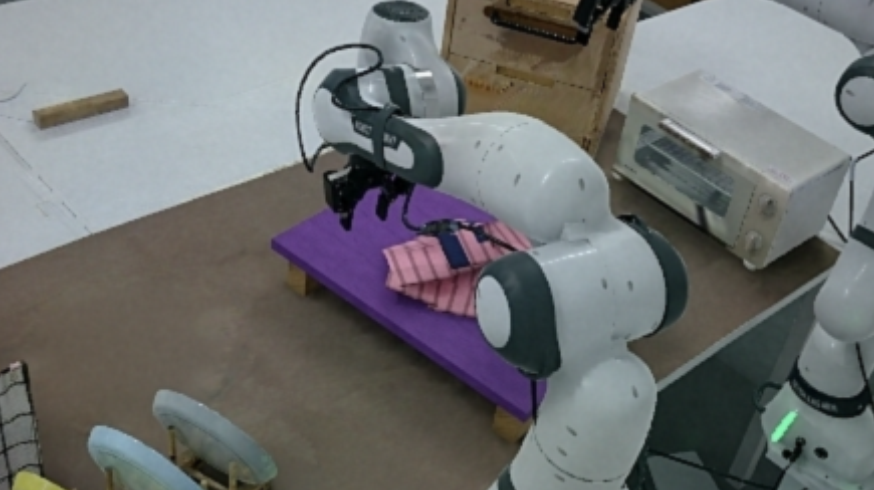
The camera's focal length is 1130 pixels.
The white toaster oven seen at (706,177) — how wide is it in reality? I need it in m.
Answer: The breadth of the white toaster oven seen at (706,177) is about 0.27m.
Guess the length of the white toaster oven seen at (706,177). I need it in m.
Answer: The object referred to as the white toaster oven seen at (706,177) is roughly 0.42m long.
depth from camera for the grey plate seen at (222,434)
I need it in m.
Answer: The grey plate seen at (222,434) has a depth from the camera of 1.37m.
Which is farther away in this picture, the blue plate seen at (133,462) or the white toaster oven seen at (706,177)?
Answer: Comparing how far the blue plate seen at (133,462) and the white toaster oven seen at (706,177) are from the camera, the farther is the white toaster oven.
